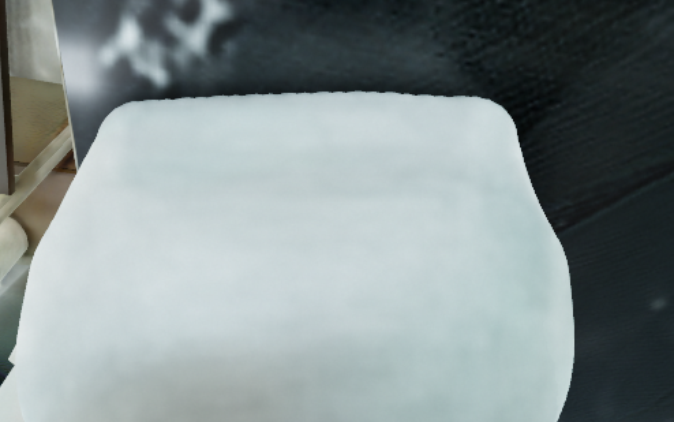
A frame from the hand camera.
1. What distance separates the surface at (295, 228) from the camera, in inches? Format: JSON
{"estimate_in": 2.4}
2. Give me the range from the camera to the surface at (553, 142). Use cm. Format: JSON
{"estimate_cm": 11.7}
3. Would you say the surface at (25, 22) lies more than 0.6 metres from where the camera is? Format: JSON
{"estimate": true}
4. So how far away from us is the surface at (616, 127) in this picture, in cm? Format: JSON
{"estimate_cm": 11.5}
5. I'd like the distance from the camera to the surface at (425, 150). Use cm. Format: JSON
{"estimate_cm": 8.5}
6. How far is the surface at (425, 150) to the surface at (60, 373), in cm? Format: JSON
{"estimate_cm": 6.2}
